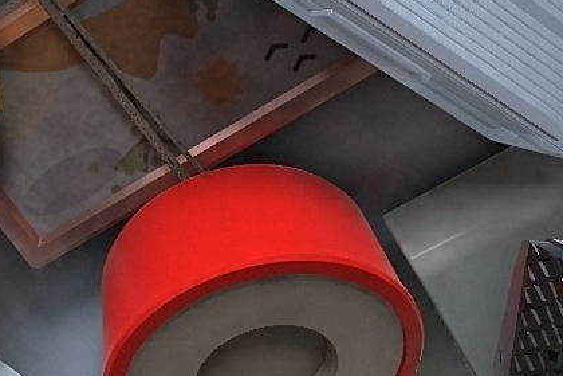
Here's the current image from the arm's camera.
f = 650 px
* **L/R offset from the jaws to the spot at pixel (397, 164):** 3 centimetres right
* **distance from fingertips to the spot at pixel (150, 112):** 4 centimetres
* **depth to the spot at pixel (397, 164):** 13 centimetres
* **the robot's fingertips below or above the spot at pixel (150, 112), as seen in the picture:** below
